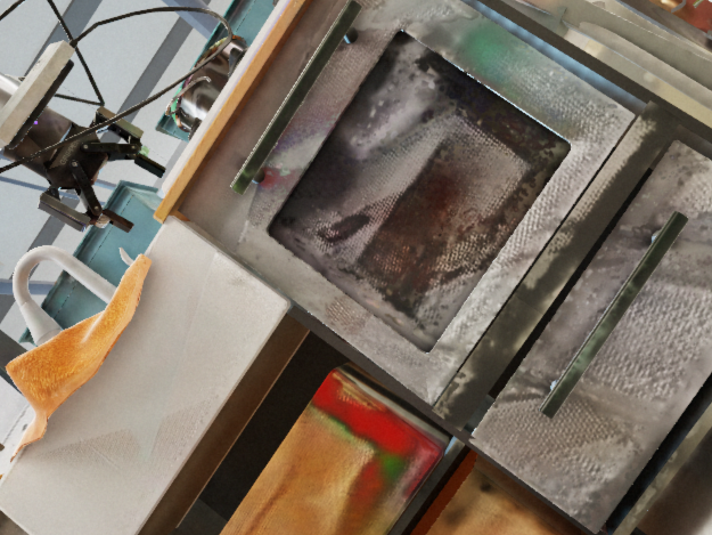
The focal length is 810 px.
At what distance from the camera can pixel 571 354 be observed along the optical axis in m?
0.72

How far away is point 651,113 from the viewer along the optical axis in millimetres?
704

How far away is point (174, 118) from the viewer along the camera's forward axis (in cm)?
93.0

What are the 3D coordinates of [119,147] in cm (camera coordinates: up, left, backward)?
(14.2, 28.2, -96.8)

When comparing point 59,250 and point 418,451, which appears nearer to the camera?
point 418,451

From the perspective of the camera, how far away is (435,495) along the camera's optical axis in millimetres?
1001

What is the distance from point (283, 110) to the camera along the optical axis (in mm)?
737

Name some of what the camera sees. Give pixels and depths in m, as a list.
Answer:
- oven door (358, 189): 0.767 m
- grey faucet spout (47, 326): 1.046 m
- orange cloth (72, 364): 0.775 m

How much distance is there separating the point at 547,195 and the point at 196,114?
0.40 meters

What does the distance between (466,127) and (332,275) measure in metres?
0.19

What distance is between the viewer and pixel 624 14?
1435 millimetres

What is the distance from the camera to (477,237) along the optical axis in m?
0.74

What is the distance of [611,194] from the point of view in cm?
71.0

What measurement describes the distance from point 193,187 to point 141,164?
0.23 meters

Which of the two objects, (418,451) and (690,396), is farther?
(418,451)

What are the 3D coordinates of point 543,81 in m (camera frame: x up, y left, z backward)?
(0.166, -0.168, -0.727)

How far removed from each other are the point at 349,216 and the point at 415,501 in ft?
0.89

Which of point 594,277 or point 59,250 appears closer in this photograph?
point 594,277
